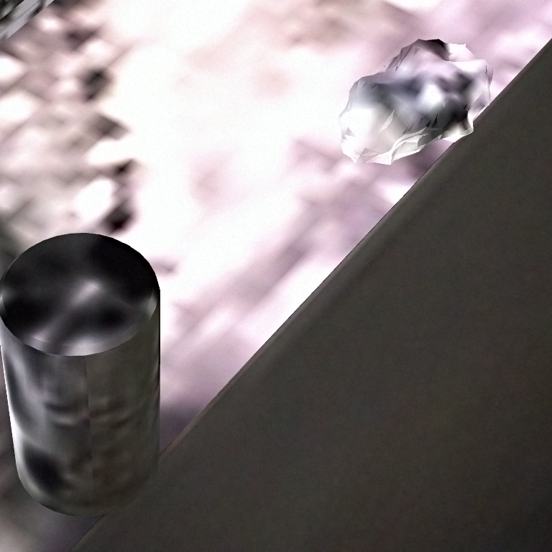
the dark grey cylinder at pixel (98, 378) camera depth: 51.2 centimeters
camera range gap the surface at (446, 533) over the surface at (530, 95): 19.4 centimeters
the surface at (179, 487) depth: 59.7 centimeters
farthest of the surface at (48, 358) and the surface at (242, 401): the surface at (242, 401)
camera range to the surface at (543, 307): 85.3 centimeters
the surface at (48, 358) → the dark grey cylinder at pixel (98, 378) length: 1.5 centimeters
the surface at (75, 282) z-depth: 51.8 centimeters
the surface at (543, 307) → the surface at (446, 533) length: 11.7 centimeters
